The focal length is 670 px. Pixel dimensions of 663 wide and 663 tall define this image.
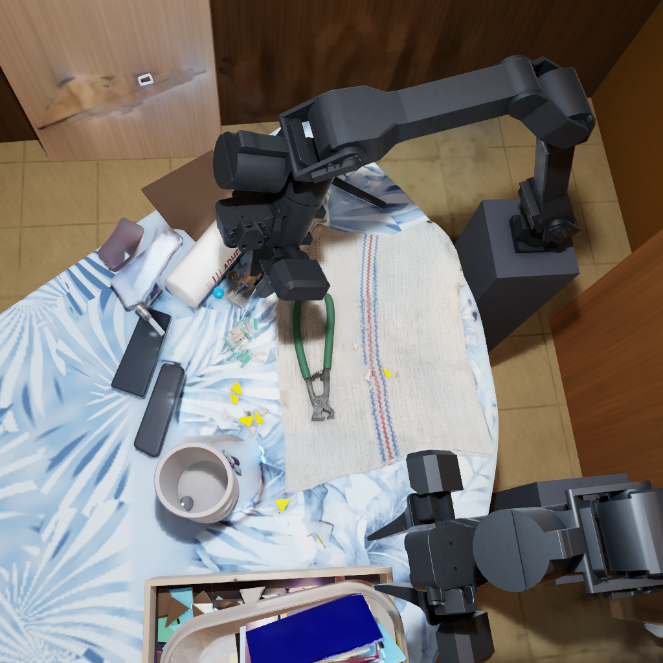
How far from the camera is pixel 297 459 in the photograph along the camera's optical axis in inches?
36.96

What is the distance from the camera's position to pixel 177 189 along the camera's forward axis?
1050 mm

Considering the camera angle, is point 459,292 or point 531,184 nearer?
point 531,184

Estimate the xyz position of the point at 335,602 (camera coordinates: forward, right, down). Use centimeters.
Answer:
(74.9, 0.5, 30.4)

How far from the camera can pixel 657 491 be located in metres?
0.507

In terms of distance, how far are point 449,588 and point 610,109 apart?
6.311ft

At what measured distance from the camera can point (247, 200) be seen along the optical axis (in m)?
0.752

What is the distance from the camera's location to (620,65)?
1991 mm

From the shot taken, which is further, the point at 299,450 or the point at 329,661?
the point at 299,450

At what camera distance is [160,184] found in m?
1.050

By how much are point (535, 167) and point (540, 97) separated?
23.6 centimetres

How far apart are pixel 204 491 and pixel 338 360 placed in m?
0.266

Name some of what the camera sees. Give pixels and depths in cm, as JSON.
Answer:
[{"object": "dark blue tile", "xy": [321, 641], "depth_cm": 70.2}, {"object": "whitish wavy block", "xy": [157, 258], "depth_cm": 97.1}, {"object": "grey vase", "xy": [207, 479], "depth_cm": 91.0}, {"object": "wooden box", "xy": [149, 649], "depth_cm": 77.8}, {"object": "black case", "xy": [169, 385], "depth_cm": 93.7}, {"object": "green handled tile nipper", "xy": [318, 403], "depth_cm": 94.8}]

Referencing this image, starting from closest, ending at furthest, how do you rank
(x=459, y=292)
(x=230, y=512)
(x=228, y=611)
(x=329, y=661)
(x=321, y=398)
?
(x=329, y=661) < (x=228, y=611) < (x=230, y=512) < (x=321, y=398) < (x=459, y=292)

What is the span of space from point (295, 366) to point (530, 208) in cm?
40.5

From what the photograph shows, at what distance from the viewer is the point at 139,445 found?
0.907 metres

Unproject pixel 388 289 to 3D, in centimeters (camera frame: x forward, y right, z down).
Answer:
(103.2, 8.8, -6.6)

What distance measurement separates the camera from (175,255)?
3.338 feet
